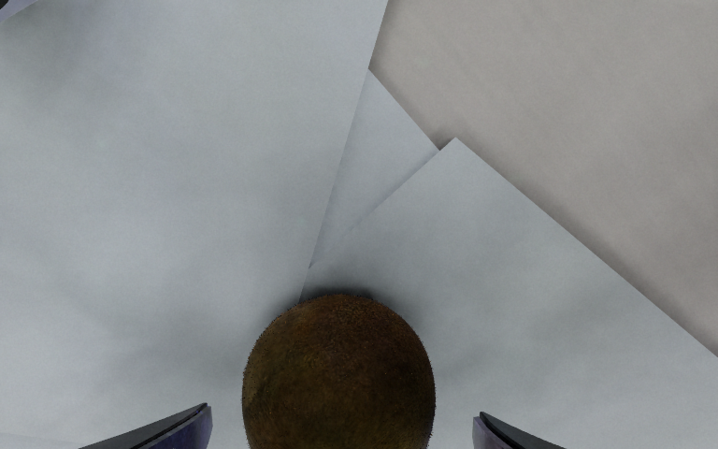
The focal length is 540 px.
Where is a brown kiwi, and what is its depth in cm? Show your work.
Location: (311, 369)
Edges: (244, 370), (431, 370)
Apparent size = 431 - 244 = 187 px
Physical size ≈ 5.2 cm
Distance = focal length * physical size / apparent size = 540 * 5.2 / 187 = 15.0 cm
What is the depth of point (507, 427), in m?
0.144
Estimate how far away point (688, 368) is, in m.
0.201
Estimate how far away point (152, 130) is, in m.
0.137
